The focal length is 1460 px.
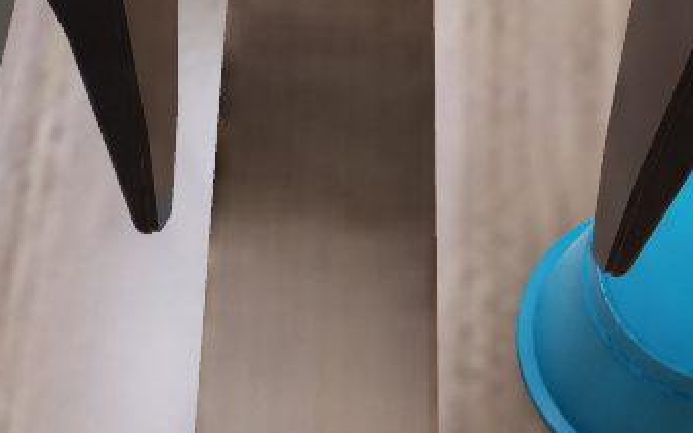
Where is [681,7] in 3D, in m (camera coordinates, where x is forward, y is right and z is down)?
(0.153, 0.035, -0.022)

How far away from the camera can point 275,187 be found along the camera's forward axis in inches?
7.01

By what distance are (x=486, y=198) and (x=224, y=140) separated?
0.627ft

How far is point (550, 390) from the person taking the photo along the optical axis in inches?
13.21

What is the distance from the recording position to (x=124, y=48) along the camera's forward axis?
152mm

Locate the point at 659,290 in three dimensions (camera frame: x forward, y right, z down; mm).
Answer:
(308, 66, 16)

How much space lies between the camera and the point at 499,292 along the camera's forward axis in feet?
1.158

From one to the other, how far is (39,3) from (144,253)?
81mm

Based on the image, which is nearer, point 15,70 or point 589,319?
point 589,319

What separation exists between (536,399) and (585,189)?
0.060 m

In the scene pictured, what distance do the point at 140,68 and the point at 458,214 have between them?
0.212m

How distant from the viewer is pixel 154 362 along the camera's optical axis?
339 millimetres

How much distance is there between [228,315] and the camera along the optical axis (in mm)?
170

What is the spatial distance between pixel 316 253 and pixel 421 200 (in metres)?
0.015

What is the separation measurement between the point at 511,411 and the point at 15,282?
0.397 feet

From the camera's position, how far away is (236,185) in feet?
0.584

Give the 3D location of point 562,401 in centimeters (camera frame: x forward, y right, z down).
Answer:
(33.2, 4.9, 4.2)

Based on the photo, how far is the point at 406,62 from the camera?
7.38 inches

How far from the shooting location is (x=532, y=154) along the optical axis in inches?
14.66
